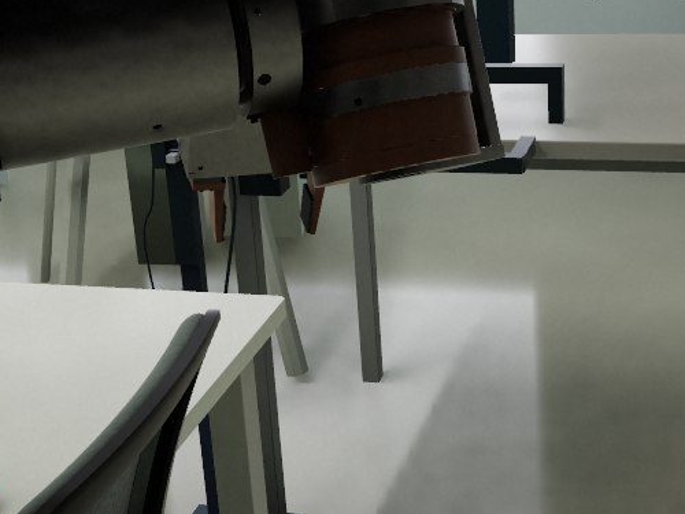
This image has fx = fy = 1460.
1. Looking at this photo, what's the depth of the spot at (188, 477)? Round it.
about 3.0 metres
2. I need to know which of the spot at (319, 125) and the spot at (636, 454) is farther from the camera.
the spot at (636, 454)
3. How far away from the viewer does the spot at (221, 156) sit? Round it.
about 1.2 metres
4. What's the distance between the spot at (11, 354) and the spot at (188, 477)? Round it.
about 1.3 metres
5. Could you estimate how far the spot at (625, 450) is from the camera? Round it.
about 3.0 metres
